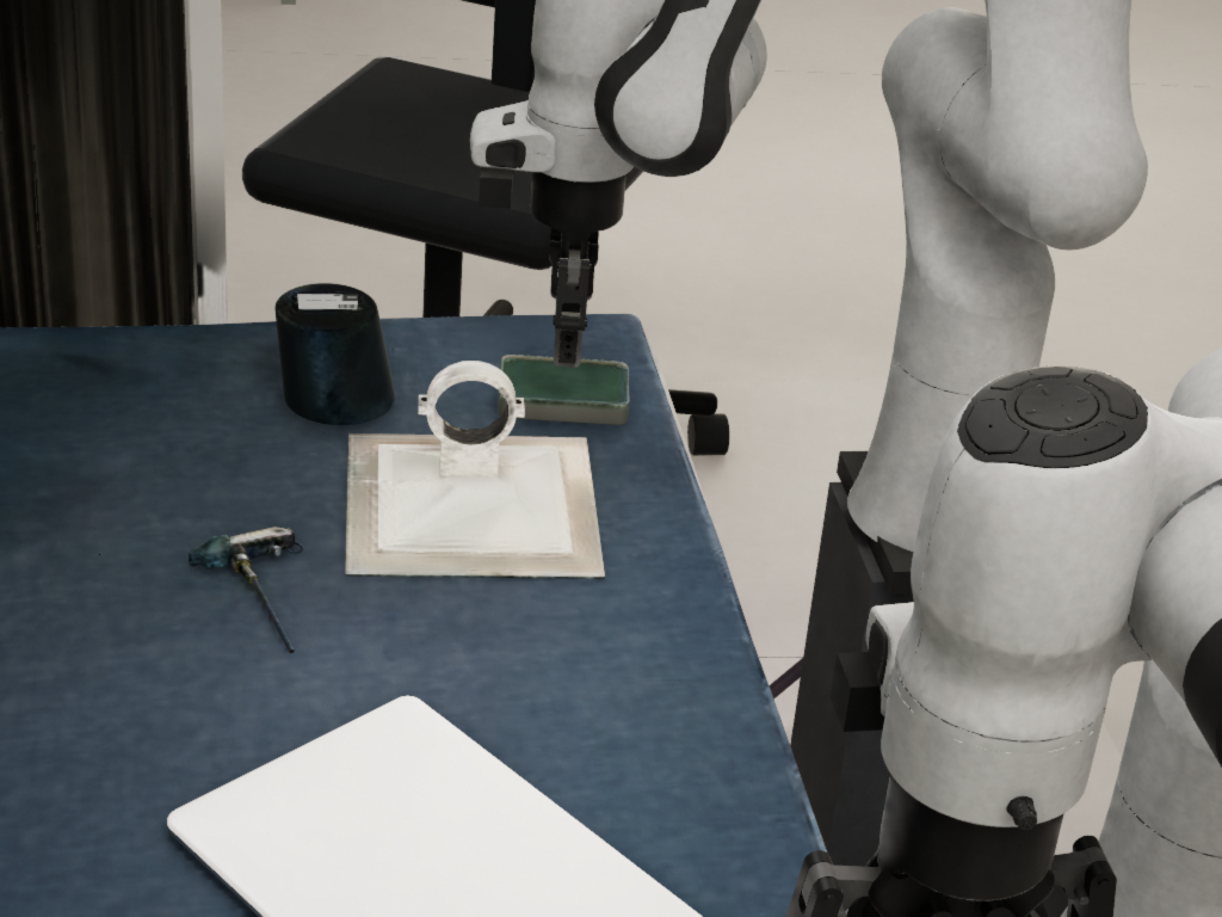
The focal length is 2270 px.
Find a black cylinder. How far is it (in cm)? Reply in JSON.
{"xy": [333, 354], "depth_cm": 182.7}
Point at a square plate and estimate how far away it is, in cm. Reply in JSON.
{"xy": [507, 525], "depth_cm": 172.7}
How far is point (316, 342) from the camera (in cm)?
182.2
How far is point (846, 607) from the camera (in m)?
1.801
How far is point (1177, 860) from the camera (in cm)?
126.6
